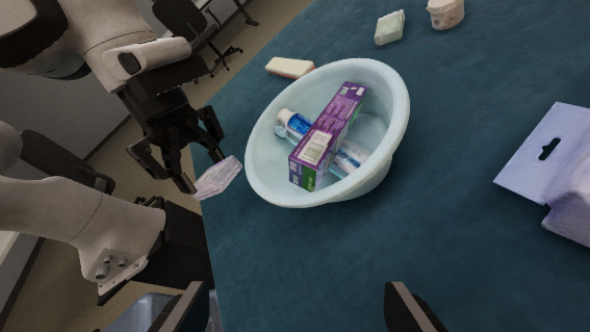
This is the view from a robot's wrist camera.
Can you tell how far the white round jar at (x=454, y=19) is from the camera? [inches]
Its depth is about 15.5 in.
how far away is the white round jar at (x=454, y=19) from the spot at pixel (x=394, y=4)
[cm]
About 19.9 cm apart.
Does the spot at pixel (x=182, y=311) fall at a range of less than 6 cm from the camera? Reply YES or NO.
NO
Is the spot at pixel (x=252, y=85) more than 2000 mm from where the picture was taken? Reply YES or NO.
NO
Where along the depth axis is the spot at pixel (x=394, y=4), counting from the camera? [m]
About 0.539 m.
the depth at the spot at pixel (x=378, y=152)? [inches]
9.9 in from the camera.
